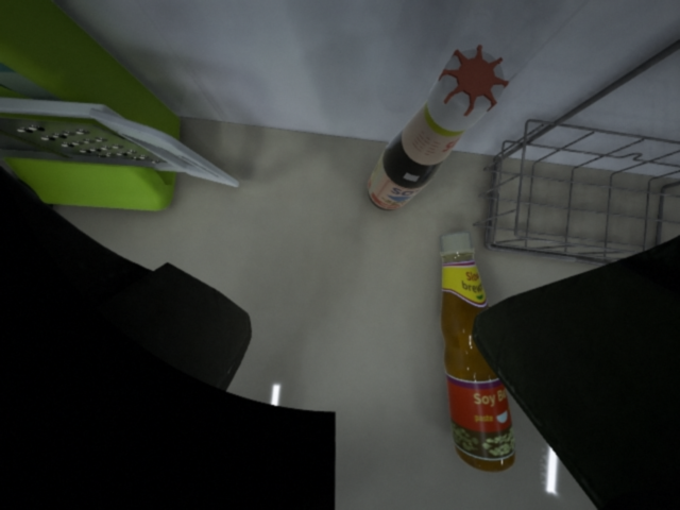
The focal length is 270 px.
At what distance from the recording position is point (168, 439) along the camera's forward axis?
0.054 ft

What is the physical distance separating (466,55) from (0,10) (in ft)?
0.79

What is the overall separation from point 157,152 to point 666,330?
0.927 ft

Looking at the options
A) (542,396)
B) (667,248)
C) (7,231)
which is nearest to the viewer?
(7,231)

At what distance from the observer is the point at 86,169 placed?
255 millimetres

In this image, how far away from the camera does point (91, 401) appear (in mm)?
15

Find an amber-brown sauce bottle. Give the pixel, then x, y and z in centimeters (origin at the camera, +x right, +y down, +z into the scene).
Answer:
(485,395), at (13.5, 13.1, 25.3)

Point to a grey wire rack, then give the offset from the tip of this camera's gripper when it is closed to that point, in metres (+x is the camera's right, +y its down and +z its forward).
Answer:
(670, 48), offset (0.178, -0.136, 0.049)

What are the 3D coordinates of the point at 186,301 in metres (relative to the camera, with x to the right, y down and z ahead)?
(-0.036, 0.011, 0.064)

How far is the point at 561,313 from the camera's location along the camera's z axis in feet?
0.21

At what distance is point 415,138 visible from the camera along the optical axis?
0.17m

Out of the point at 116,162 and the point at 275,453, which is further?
the point at 116,162

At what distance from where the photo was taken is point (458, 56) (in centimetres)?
12.4

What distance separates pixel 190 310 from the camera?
66mm

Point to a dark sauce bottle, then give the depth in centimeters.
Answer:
(404,162), 19.2 centimeters

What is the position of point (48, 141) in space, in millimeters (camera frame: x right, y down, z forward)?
(-240, -93, 224)

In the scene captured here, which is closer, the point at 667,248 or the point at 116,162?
the point at 667,248

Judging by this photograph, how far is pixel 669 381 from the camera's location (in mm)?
43

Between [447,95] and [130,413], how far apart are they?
0.15 meters

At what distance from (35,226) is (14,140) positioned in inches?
12.68
